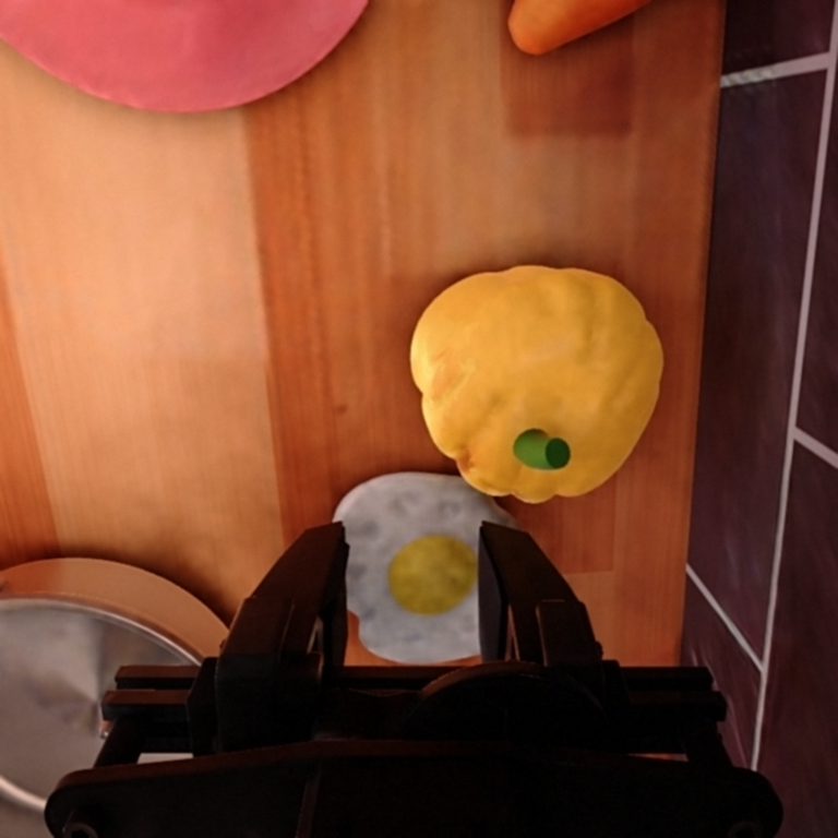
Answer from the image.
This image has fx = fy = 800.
**Question:** Is the spot at column 37, row 422 higher or lower than the gripper's aim point in the wrist camera, and by what distance? [cm]
**Answer:** up: 2.3

**Question:** How far left or right of the fingertips is the spot at column 728, row 394? [cm]
**Answer:** right: 7.3

**Question:** Figure out the three-component gripper-frame offset to the spot at column 393, row 312. [cm]
**Answer:** left: 0.5, up: 4.9 and forward: 4.1

**Question:** How far to the left or right of where the gripper is pointing is the spot at column 37, row 422? [cm]
**Answer:** left: 9.3

**Question:** Along the approach direction, how far is the spot at column 728, row 394 past the fingertips? [cm] Just the number.
**Answer:** 2.8

**Question:** In its own camera frame, must the tool tip rise or drop to point straight at the spot at column 728, row 394?
**Answer:** up

**Question:** How far past the fingertips, in the pointing direction, is the spot at column 37, row 422? [cm] Just the number.
**Answer:** 3.6

